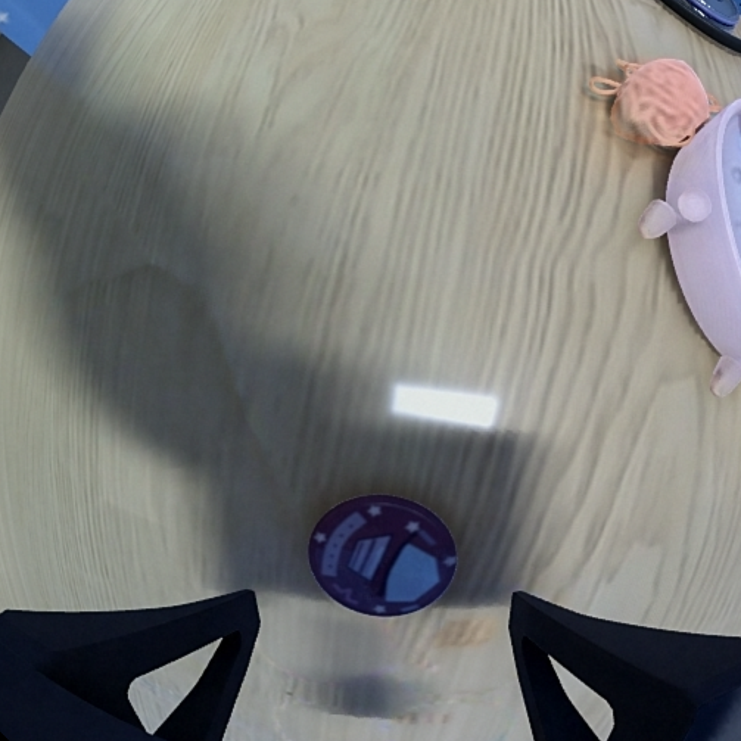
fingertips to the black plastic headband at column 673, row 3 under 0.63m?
yes
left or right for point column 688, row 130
Should be right.
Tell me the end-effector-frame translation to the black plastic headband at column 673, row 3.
Go 0.161m to the right, 0.276m up and 0.024m forward.
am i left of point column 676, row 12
yes
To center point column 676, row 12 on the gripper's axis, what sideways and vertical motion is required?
Aligning the claw with point column 676, row 12 in the gripper frame takes 0.164m to the right and 0.273m up.
